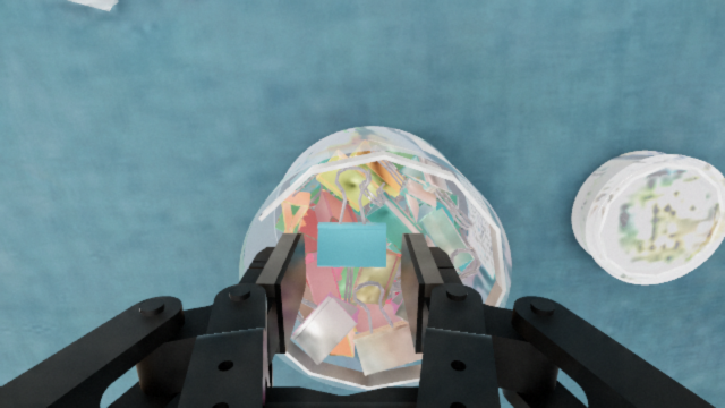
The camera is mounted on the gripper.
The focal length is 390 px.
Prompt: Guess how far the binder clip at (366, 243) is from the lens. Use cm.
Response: That's 14.1 cm.

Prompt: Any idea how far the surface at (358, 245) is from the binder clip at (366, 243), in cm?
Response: My estimate is 0.3 cm.

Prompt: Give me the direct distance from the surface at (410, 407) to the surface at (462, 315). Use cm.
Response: Straight line: 2.8 cm.

